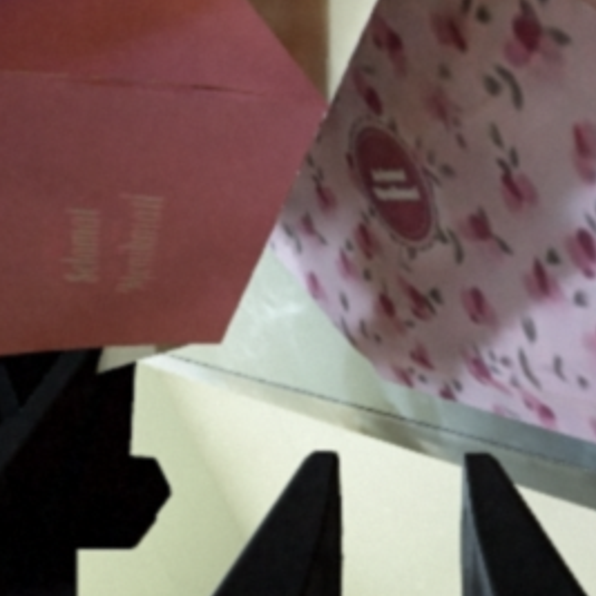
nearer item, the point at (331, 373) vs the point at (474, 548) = point at (474, 548)
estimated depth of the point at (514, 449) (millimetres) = 330
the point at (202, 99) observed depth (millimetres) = 167
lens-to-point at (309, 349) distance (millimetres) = 460
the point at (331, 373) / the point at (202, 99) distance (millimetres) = 292
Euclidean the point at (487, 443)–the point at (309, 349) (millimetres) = 132
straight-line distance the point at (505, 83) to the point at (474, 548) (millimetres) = 148
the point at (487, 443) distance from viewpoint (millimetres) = 344
